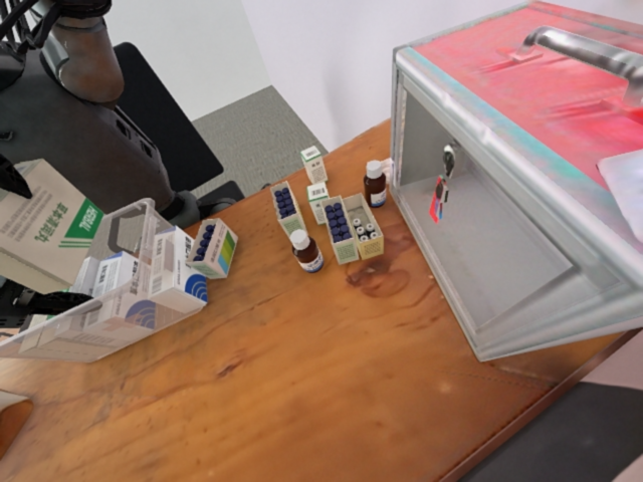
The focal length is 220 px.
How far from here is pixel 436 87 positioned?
0.697 feet

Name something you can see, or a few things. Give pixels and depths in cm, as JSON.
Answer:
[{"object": "small white box", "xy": [319, 191], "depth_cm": 42.0}, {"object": "clear plastic container", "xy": [141, 312], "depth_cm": 35.7}, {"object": "red silver case", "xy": [618, 247], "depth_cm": 10.6}, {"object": "cream green medicine box", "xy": [60, 229], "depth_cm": 28.6}]

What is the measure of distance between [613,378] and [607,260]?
22.8cm

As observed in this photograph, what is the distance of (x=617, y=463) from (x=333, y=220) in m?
0.357

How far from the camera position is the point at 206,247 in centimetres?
43.0

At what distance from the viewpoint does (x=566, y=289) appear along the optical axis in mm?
142

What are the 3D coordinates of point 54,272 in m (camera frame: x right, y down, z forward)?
(-0.314, 0.037, 0.261)

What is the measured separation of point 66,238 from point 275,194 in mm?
312

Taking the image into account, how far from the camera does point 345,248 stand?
0.372 meters

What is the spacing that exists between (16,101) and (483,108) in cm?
55.9

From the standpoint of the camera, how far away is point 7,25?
8.03 inches

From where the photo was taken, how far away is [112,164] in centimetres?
40.2

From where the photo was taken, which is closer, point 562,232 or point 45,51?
point 562,232

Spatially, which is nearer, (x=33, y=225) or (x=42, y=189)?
(x=33, y=225)

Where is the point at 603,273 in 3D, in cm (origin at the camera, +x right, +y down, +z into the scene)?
(15.1, 1.8, 11.9)

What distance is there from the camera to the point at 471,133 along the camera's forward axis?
0.183m

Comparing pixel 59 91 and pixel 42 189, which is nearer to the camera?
pixel 42 189

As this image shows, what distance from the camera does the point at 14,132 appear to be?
312mm
